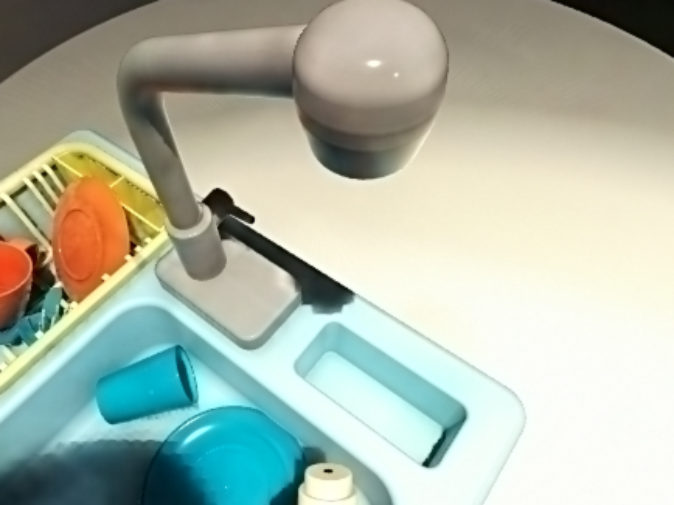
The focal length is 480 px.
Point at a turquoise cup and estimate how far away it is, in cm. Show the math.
Pixel: (137, 392)
Edge pixels: (96, 397), (194, 373)
Size in the image = √((194 − 96)² + (397 − 373)²) = 101 px
True size ≈ 6.3 cm
Depth = focal length × true size / size in the image = 480 × 6.3 / 101 = 29.9 cm
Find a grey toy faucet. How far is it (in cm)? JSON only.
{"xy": [367, 80], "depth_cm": 9.2}
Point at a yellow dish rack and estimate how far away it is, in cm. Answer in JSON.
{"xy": [137, 208], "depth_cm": 37.5}
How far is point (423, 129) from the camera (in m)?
0.104
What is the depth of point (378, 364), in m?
0.282
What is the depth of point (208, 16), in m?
0.650
